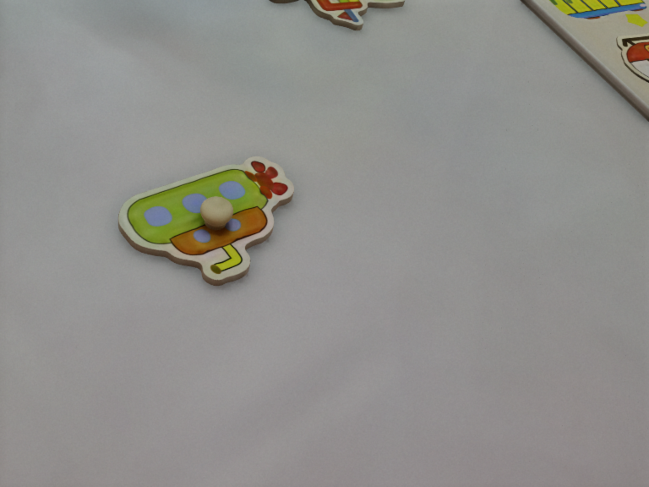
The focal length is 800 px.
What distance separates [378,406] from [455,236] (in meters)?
0.093

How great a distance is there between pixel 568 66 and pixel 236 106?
193 millimetres

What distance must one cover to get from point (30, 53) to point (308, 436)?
221mm

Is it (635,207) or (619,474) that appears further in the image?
(635,207)

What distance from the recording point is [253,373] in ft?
0.901

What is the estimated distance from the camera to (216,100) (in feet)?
1.202

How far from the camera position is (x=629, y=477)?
0.903 feet

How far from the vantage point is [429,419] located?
0.276 meters

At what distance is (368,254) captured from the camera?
0.321m

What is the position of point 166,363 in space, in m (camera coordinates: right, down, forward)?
(-0.053, 0.041, 0.271)

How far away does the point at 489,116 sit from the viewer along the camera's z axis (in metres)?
0.397

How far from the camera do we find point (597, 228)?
1.171 feet

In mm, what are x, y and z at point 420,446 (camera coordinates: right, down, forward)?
(32, 68, 268)

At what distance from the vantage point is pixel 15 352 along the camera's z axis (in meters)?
0.263

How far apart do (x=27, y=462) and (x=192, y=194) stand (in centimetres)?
12.2

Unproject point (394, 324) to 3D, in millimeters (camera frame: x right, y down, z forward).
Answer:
(26, 30, 300)

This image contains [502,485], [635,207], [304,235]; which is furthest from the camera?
[635,207]

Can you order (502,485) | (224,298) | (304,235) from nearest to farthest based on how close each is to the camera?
(502,485) < (224,298) < (304,235)

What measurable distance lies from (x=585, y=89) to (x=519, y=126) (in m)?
0.060

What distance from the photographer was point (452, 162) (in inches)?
14.50

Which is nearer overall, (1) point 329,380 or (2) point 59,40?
(1) point 329,380

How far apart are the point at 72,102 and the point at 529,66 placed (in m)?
0.239

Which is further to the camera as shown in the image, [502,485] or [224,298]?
[224,298]
